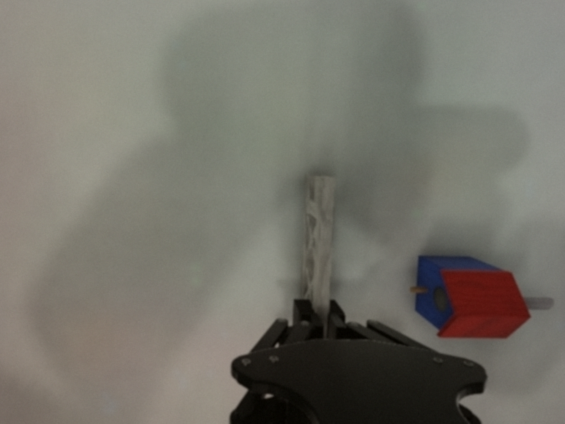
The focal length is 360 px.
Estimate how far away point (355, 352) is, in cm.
13.4
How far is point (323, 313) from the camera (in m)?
0.174
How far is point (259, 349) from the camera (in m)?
0.139
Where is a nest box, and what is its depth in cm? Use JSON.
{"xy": [450, 302], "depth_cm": 17.4}
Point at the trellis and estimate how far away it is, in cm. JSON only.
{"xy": [321, 268], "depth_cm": 17.3}
